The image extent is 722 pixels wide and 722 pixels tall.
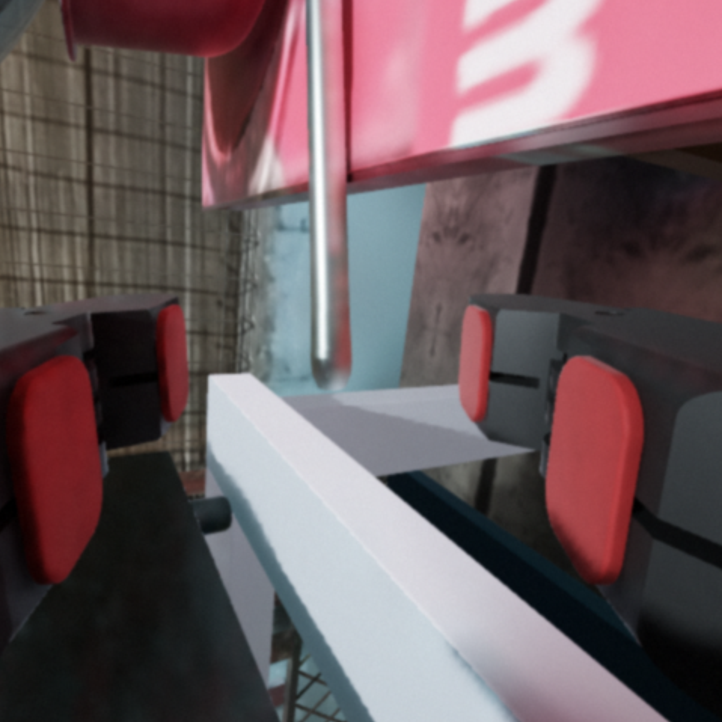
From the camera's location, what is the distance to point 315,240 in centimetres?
16.1

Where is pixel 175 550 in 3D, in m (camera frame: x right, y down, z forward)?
(-0.091, 0.093, 0.227)

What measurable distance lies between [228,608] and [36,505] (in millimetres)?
154

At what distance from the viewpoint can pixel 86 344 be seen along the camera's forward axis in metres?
0.106

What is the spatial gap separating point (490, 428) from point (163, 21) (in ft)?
0.765

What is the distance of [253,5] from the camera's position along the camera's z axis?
0.742 ft

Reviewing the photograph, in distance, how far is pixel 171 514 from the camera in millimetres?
256

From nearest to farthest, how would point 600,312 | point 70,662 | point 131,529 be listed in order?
point 600,312
point 70,662
point 131,529

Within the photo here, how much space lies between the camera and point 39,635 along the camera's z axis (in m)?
0.169

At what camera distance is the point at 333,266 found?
161mm

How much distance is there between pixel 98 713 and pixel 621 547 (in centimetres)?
16.4

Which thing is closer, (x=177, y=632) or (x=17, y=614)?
(x=17, y=614)

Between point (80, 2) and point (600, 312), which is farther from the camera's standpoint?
point (80, 2)

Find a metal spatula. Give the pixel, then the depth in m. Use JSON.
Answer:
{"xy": [330, 202], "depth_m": 0.159}

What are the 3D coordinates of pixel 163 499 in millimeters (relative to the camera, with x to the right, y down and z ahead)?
(-115, 81, 270)

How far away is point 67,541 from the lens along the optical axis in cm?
7.4

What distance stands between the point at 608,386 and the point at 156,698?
0.553 ft

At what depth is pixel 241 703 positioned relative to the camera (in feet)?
0.510
